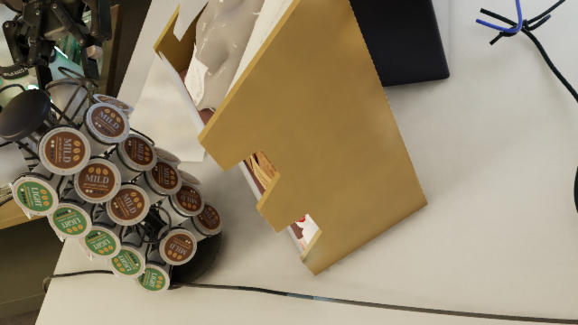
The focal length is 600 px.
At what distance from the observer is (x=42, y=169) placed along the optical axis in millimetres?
651

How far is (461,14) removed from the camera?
94.7cm

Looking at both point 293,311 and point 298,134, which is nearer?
point 298,134

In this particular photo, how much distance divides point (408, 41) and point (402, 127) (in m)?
0.125

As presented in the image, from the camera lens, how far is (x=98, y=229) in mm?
720

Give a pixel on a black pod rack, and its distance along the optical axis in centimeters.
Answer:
[22,115], 63.7 centimeters

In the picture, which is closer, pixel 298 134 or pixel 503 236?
pixel 298 134

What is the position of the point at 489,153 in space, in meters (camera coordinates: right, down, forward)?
(0.266, -0.011, 0.797)

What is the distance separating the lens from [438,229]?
30.14 inches

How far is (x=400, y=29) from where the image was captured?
32.07 inches

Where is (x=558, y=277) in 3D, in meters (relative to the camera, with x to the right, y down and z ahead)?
(0.306, 0.131, 0.680)

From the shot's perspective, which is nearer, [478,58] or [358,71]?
[358,71]

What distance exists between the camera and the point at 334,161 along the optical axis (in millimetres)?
647

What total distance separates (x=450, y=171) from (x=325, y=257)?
204 mm

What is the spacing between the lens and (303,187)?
2.152 ft

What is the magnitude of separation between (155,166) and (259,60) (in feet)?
0.943

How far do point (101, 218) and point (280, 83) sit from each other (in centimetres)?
33.1

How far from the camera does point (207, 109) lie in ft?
2.077
